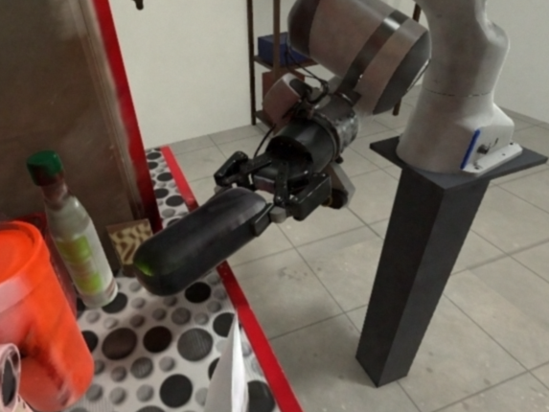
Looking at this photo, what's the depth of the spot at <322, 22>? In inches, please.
roughly 17.7 inches
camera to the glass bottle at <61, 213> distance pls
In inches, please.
roughly 14.4 inches
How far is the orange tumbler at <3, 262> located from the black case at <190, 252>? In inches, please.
roughly 6.4 inches
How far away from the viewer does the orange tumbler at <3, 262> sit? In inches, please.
roughly 10.3 inches
